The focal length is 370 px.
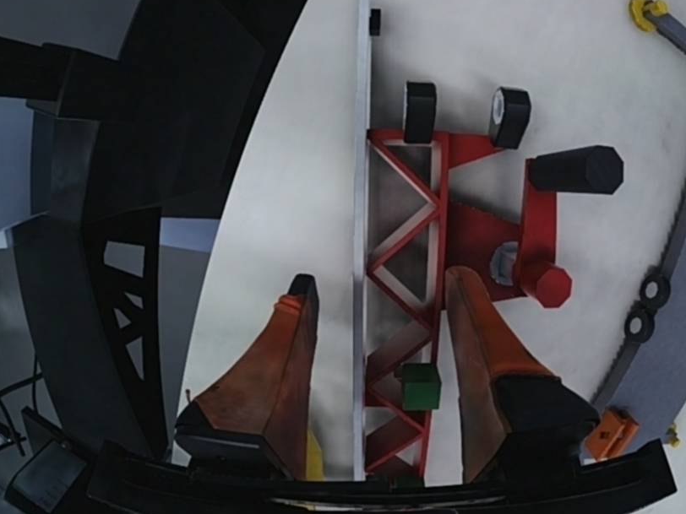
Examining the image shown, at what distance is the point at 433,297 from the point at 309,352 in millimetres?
57

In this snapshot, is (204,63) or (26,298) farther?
(204,63)

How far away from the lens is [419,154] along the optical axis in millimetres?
175

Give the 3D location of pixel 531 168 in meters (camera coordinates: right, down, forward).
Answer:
(0.070, -0.033, 0.124)

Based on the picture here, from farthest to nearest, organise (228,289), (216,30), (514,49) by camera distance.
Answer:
(216,30), (228,289), (514,49)

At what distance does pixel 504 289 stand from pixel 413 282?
0.156 ft

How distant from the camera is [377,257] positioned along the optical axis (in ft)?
0.501

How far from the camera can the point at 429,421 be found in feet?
0.531

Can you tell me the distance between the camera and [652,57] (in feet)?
0.484

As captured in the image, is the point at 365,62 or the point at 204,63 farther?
the point at 204,63

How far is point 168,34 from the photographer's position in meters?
0.302

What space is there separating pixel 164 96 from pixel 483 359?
0.405 meters

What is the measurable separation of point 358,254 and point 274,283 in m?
0.071

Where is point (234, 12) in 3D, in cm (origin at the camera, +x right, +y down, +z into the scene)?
(-21.3, -45.0, 57.2)

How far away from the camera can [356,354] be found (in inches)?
5.93

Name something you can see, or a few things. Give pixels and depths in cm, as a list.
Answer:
- black handle (566, 173): 9.7 cm

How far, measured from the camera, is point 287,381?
0.098 m

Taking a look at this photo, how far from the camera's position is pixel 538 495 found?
7.6 centimetres
